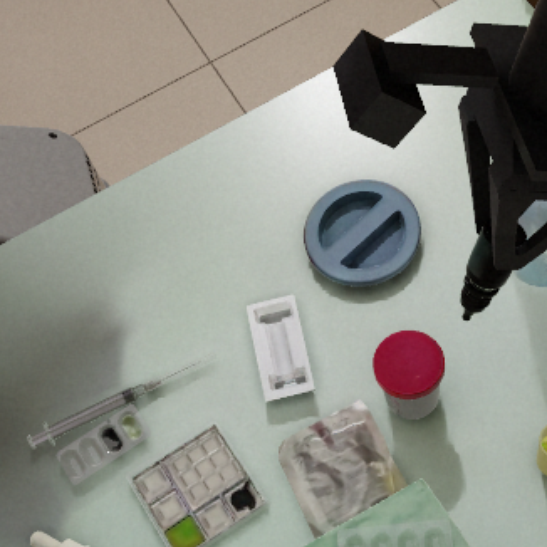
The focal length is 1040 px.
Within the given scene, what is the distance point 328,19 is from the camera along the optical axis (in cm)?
190.3

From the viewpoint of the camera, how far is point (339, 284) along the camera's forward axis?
79.4cm

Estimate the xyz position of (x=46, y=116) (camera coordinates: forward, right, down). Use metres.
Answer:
(1.899, -0.405, -0.279)

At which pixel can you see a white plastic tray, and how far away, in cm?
(286, 346), 77.0 cm

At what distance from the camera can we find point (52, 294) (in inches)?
32.77

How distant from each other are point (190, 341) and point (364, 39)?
0.392m

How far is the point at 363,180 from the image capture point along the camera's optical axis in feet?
2.697

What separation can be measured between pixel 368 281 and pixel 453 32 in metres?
0.255

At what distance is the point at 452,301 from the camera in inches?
30.39

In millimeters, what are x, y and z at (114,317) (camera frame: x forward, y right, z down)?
(813, -123, 35)

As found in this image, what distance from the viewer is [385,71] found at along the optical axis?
1.429ft

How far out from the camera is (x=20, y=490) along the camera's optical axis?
0.755 meters

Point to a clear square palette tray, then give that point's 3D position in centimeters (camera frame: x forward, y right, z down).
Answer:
(188, 492), at (73.2, -6.0, 15.5)

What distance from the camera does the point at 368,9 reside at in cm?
189.9

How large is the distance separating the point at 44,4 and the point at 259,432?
4.896 feet
